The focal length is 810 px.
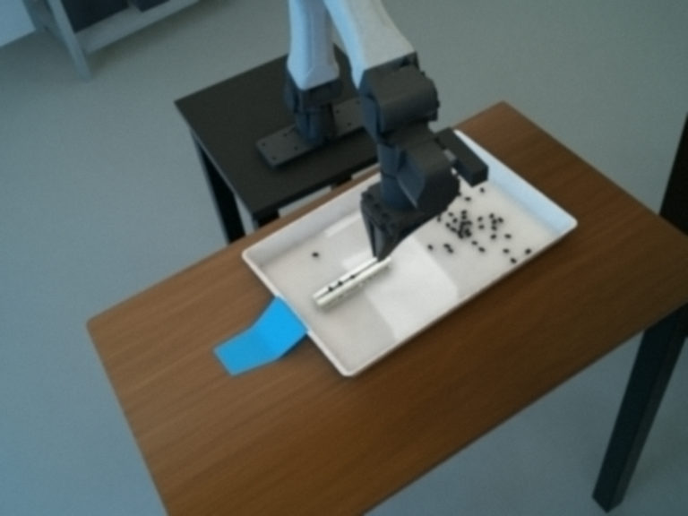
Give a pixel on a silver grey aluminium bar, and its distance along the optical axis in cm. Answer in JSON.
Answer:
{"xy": [372, 269], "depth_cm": 112.0}

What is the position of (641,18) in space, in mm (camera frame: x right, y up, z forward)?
(979, 788, 2670)

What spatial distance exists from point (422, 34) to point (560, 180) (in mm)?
1640

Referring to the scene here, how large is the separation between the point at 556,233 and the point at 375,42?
42.0 cm

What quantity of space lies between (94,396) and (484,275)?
3.856 feet

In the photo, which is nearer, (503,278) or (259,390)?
(259,390)

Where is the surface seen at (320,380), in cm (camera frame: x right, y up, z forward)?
(-3.0, -15.7, 104.0)

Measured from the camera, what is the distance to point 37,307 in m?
2.131

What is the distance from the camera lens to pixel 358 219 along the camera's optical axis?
1.209 meters

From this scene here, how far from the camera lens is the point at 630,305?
106.7 cm

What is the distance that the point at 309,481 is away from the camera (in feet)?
3.125

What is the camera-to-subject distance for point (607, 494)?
1580 millimetres

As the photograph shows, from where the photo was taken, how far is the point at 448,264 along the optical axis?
3.732 feet

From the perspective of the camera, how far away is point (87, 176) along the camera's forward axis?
2442mm

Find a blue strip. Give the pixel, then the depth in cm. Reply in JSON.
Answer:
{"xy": [275, 337], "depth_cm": 107.8}

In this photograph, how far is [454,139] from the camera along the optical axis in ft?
3.433

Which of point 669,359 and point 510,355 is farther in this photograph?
point 669,359

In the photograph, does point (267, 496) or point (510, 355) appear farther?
point (510, 355)

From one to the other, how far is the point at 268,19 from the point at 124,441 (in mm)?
1651
